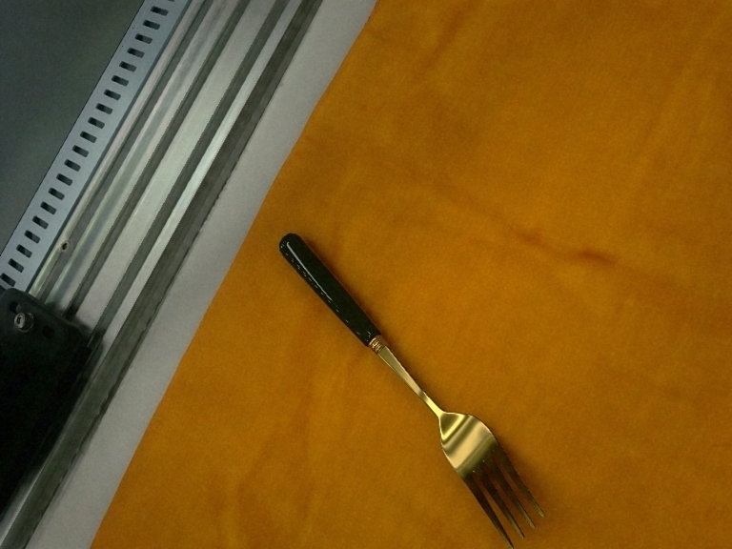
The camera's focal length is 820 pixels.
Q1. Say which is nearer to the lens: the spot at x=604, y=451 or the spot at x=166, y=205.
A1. the spot at x=604, y=451

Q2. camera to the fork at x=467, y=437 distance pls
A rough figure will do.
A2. about 37 cm

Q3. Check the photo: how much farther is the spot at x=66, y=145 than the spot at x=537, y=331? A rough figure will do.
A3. about 19 cm

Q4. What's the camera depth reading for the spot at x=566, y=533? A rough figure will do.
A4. about 34 cm

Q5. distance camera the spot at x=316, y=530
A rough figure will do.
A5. about 39 cm

